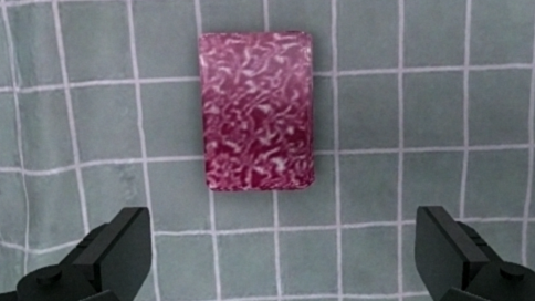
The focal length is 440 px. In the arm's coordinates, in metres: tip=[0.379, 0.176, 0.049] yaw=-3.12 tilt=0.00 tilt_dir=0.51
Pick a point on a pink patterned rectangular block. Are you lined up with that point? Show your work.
Pink patterned rectangular block: at (238, 104)
Spot straight below the gripper: (285, 146)
Gap right in the image ≈ -0.025 m
Gap up in the image ≈ 0.025 m
Image right, in the arm's axes = (cos(yaw), sin(yaw)) = (cos(-3.12), sin(-3.12)) = (-1.000, -0.022)
Image up, in the arm's axes = (-sin(yaw), cos(yaw)) = (0.022, -1.000)
Move = gap right * image right + gap up * image up = -0.025 * (-1.000, -0.022) + 0.025 * (0.022, -1.000) = (0.026, -0.024) m
New position = tip + move = (0.379, 0.176) + (0.026, -0.024) = (0.405, 0.152) m
Length of the move = sqrt(0.026^2 + (-0.024)^2) = 0.035 m
Lined up (within 0.02 m)? 0.035 >= 0.02, so no
